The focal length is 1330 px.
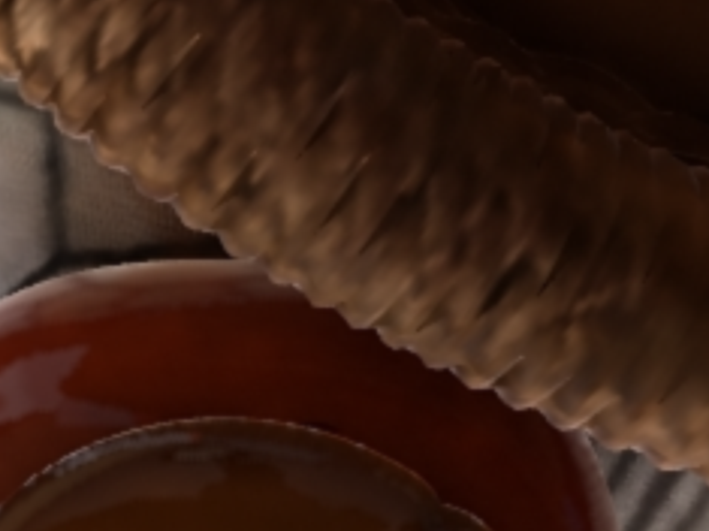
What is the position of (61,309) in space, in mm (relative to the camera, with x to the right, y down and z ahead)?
(-31, 5, 140)

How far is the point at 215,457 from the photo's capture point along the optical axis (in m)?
0.119

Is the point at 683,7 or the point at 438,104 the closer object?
the point at 438,104

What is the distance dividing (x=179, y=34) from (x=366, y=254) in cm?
2.3

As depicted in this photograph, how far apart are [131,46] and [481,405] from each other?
5.4 cm

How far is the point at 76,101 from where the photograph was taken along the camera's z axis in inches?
4.26

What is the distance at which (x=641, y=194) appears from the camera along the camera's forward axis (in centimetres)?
11.3

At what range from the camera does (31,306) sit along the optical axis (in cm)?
14.2

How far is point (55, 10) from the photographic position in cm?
10.5

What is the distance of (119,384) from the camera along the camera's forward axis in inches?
5.13

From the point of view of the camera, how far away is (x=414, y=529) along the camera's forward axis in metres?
0.120

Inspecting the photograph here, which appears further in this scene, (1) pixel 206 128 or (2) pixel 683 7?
(2) pixel 683 7

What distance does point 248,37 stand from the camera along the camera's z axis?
0.106 meters

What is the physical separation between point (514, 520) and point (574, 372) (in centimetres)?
2.5

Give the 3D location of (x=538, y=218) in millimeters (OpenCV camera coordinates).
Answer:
(15, -4, 110)

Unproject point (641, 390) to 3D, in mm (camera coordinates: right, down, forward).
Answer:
(23, 10, 113)

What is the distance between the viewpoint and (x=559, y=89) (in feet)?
0.527

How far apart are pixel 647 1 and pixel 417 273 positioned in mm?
76

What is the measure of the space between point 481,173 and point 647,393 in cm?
2.3
